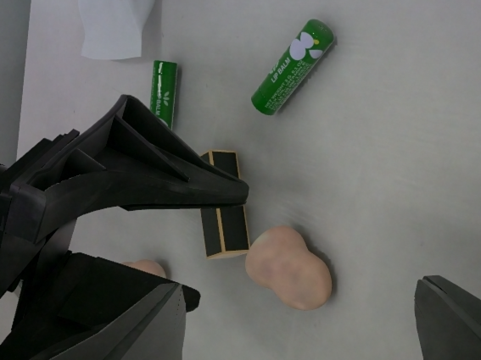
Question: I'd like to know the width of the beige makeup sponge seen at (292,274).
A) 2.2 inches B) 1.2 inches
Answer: B) 1.2 inches

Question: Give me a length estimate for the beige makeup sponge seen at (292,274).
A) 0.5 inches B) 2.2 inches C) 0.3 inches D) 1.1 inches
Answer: B) 2.2 inches

